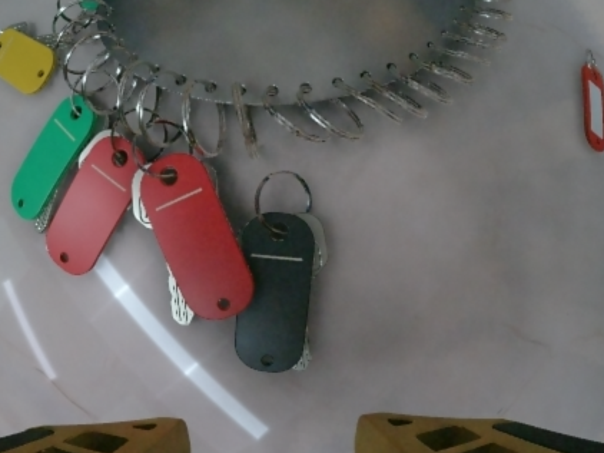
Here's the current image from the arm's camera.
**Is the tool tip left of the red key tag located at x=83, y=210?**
no

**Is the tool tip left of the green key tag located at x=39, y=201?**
no

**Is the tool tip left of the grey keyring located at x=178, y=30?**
no

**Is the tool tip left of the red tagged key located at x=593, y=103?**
yes

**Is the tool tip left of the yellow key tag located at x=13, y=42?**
no

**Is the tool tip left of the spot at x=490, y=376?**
yes

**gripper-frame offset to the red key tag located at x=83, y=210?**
left 0.062 m; up 0.058 m; forward 0.029 m

